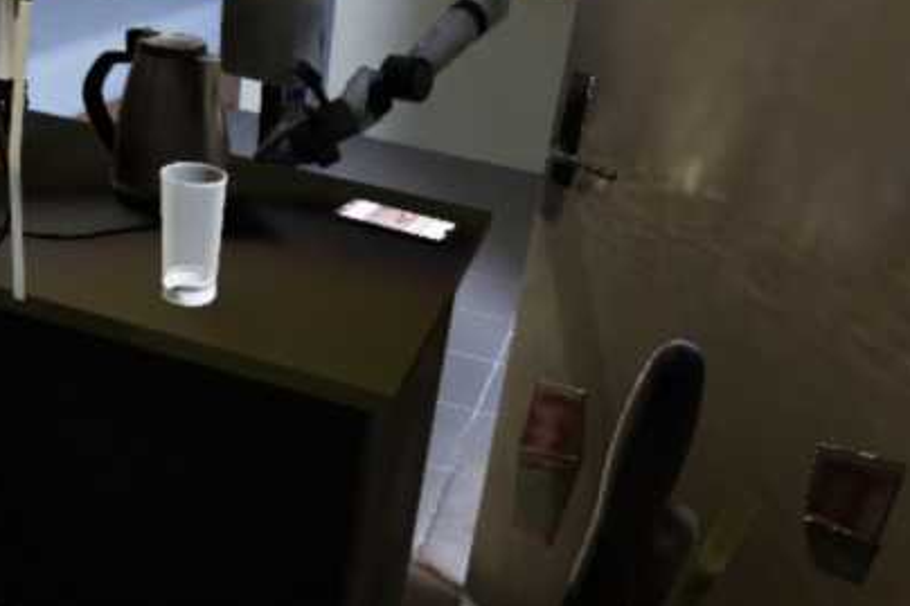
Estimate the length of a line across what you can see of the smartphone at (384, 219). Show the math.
Actual size: about 16.4 cm
Edges: (338, 207), (452, 237)
Size in the image = sqrt((452 - 338)^2 + (237 - 207)^2) = 118 px
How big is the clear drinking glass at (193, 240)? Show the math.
Actual size: about 15.0 cm
Edges: (193, 165), (193, 305)
Size in the image = 305 - 165 = 140 px
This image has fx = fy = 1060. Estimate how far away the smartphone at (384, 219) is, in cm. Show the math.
Distance = focal length * actual size / size in the image = 1060 * 16.4 / 118 = 147.3 cm
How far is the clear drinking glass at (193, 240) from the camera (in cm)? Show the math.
Distance = focal length * actual size / size in the image = 1060 * 15.0 / 140 = 113.6 cm
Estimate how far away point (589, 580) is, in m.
1.235
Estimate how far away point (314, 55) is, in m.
1.927
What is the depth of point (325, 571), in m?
1.219
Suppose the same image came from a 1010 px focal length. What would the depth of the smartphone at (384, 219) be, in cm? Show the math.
Distance = focal length * actual size / size in the image = 1010 * 16.4 / 118 = 140.4 cm
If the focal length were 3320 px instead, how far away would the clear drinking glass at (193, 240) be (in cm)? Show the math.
Distance = focal length * actual size / size in the image = 3320 * 15.0 / 140 = 355.7 cm
